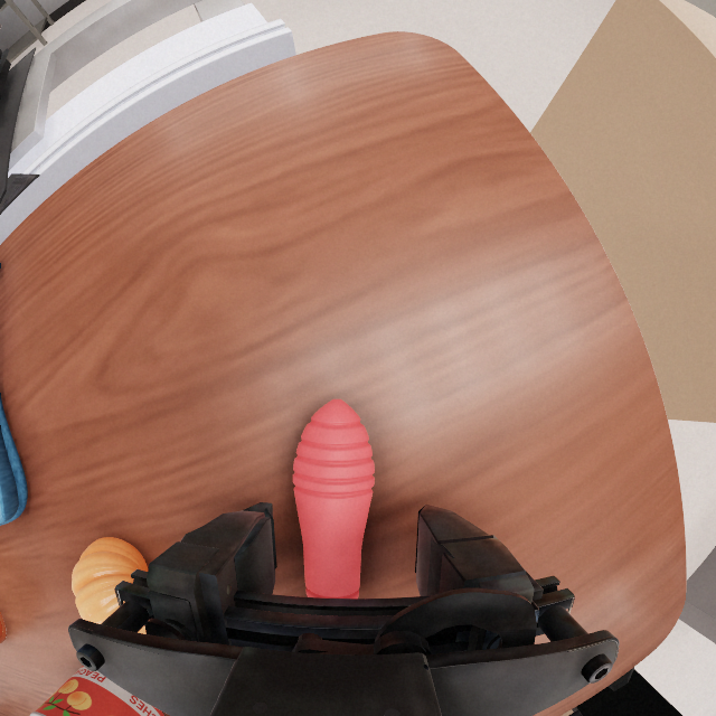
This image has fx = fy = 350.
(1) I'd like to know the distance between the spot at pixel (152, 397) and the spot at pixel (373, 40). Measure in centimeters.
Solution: My estimate is 19.9 cm.
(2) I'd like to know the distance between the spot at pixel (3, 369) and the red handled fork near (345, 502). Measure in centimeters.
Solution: My estimate is 18.6 cm.
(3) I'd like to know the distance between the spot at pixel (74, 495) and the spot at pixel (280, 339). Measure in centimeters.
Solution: My estimate is 12.1 cm.
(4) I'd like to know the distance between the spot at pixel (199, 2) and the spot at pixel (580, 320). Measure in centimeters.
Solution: My estimate is 41.0 cm.
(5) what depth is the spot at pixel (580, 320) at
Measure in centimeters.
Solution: 11.8 cm or so.
